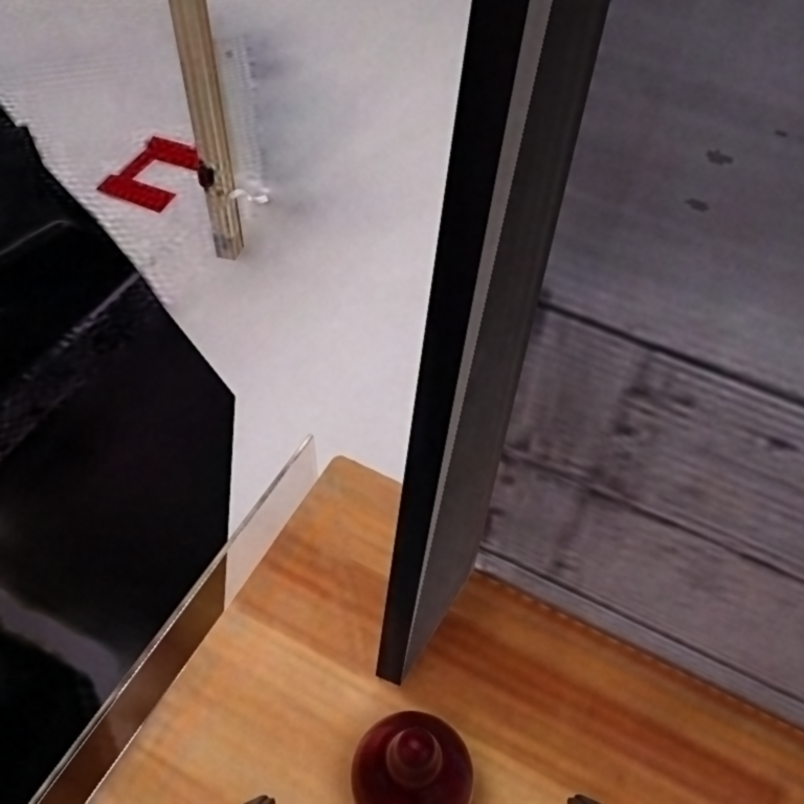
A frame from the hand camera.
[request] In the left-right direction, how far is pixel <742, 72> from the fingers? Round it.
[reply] From here, 4 centimetres to the right.
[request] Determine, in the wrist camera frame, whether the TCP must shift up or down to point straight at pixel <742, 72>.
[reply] In the picture, up.
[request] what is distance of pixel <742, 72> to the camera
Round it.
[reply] 11 centimetres.
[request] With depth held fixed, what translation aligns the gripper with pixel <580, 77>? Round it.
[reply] Adjust 2 centimetres to the right and 12 centimetres up.
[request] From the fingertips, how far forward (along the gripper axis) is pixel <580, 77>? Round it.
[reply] Roughly 2 centimetres ahead of the tips.
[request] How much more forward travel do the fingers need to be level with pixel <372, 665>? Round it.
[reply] About 8 centimetres, forward only.
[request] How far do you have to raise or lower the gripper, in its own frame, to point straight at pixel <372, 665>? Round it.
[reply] The TCP, moving up or down in the gripper frame to center on pixel <372, 665>, needs to go 4 centimetres down.
